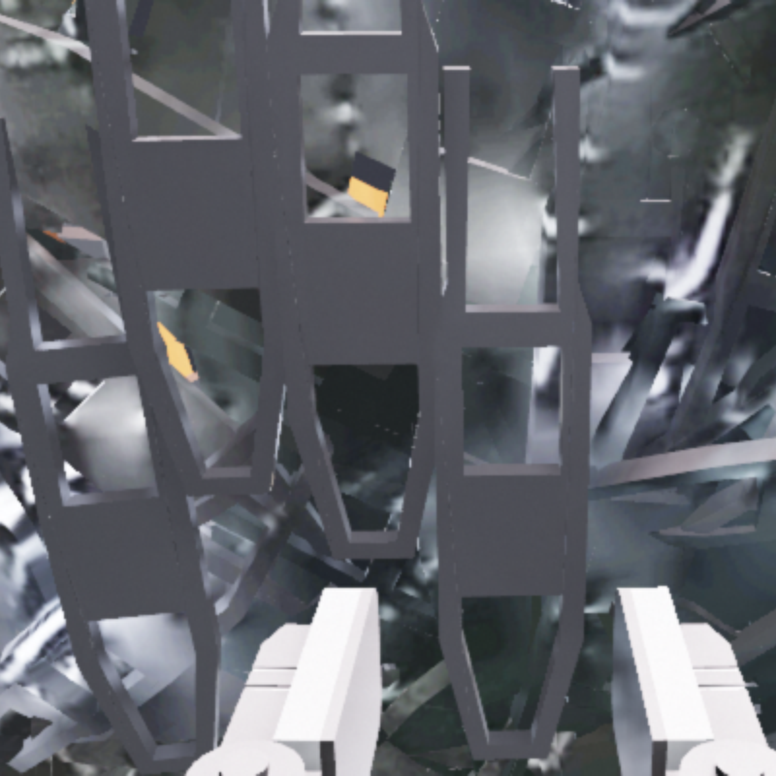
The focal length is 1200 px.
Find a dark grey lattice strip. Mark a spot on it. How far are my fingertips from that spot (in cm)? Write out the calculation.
Where the fingertips would meet: pixel (495, 671), depth ~ 16.1 cm
Dark grey lattice strip: pixel (212, 206), depth ~ 15.8 cm
Ahead = object depth - fingertip depth = 15.8 - 16.1 = -0.3 cm
Right of the fingertips ~ -3.7 cm
Down from the fingertips ~ -6.2 cm
Distance = sqrt(ahead**2 + right**2 + down**2) = sqrt((-0.3)**2 + (-3.7)**2 + (-6.2)**2) = 7.2 cm
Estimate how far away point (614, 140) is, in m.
0.165
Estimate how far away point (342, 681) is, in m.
0.139
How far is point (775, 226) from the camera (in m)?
0.173
